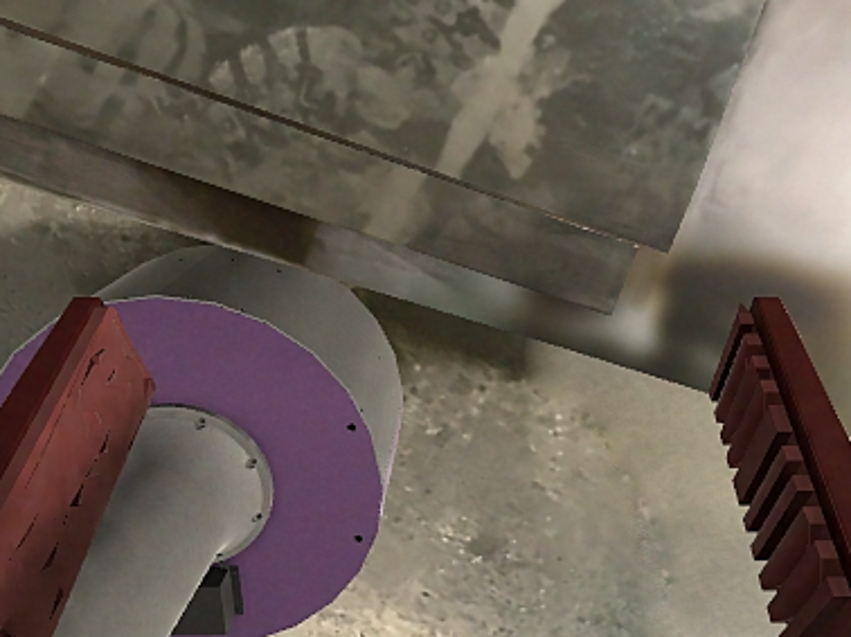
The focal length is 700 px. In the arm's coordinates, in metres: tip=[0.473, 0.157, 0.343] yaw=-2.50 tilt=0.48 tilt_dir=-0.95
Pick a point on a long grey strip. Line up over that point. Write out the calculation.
Long grey strip: pixel (561, 187)
Going straight down, the gripper lands at: (471, 118)
Gap right in the picture ≈ 0.062 m
Gap up in the picture ≈ -0.047 m
Picture right, in the arm's axes = (cos(yaw), sin(yaw)) = (cos(-2.50), sin(-2.50)) = (-0.801, -0.598)
Picture up, in the arm's axes = (-sin(yaw), cos(yaw)) = (0.598, -0.801)
Move = gap right × picture right + gap up × picture up = 0.062 × (-0.801, -0.598) + (-0.047) × (0.598, -0.801) = (-0.078, 0.001) m
Target = tip + move = (0.473, 0.157) + (-0.078, 0.001) = (0.395, 0.158) m
Length of the move = √((-0.078)² + 0.001²) = 0.078 m
Already lined up (within 0.02 m)? 0.078 ≥ 0.02, so no
